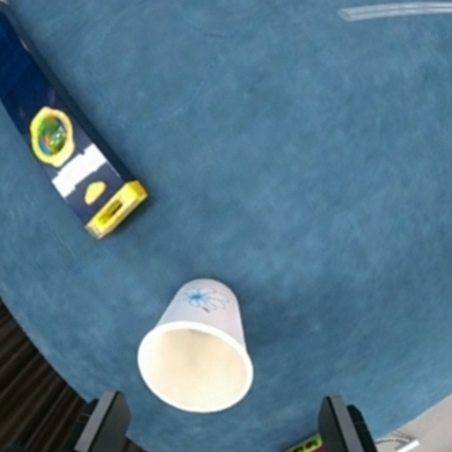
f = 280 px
You're trying to reach the white paper cup near (198, 336). Move left or right? Answer: left
how far left-right is point (102, 176) relative to the hand
Answer in cm. Roughly is fine. Answer: 9 cm to the left
left or right for point (108, 174) Answer: left
Along the approach axis only, how far from the fingertips to the white paper cup near (198, 336)? Answer in cm. Roughly is fine. Answer: 11 cm
